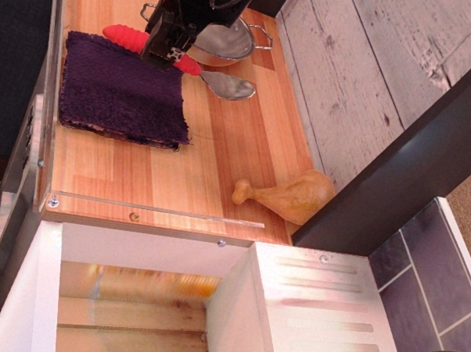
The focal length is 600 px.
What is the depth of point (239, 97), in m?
0.520
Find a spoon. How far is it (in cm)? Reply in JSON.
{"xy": [225, 90], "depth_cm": 52.3}
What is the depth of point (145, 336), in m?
0.505
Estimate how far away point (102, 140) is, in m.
0.473
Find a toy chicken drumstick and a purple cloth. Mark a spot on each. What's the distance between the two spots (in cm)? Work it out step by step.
Toy chicken drumstick: pixel (288, 203), depth ~ 50.6 cm
Purple cloth: pixel (140, 92), depth ~ 51.8 cm
Difference across the image ~ 15.9 cm
Depth difference = 51.8 - 50.6 = 1.2 cm
Total distance = sqrt(difference across the image**2 + depth difference**2) = sqrt(15.9**2 + 1.2**2) = 15.9 cm
